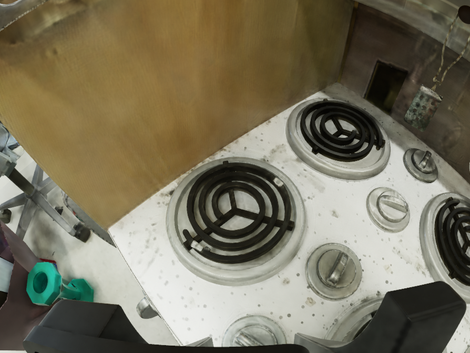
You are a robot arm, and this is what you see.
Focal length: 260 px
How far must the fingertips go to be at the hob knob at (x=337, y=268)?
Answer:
9.4 centimetres
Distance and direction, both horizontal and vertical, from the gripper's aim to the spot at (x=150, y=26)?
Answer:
Left: 6.9 centimetres, up: 19.6 centimetres
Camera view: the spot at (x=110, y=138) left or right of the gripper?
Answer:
Left
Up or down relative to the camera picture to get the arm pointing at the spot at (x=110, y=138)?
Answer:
Up
